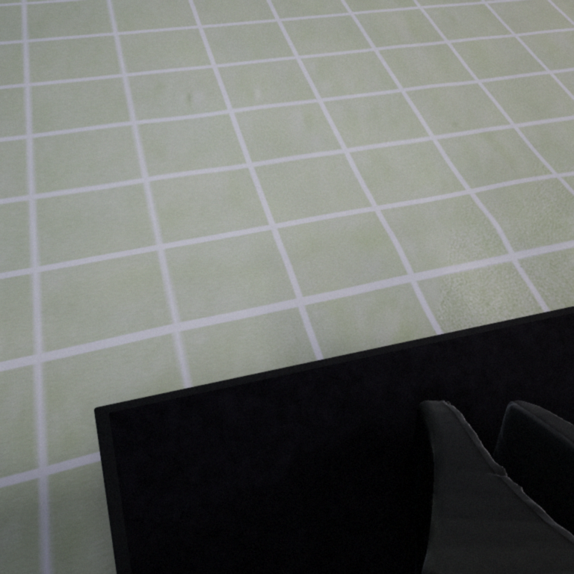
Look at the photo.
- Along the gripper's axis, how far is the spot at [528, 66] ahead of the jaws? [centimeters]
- 23 cm
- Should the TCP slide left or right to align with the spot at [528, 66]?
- right
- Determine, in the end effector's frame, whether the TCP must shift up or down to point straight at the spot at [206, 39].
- up
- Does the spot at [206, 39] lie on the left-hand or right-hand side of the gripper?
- left
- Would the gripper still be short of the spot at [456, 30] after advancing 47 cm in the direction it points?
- no
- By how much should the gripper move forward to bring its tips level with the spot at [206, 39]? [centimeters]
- 22 cm
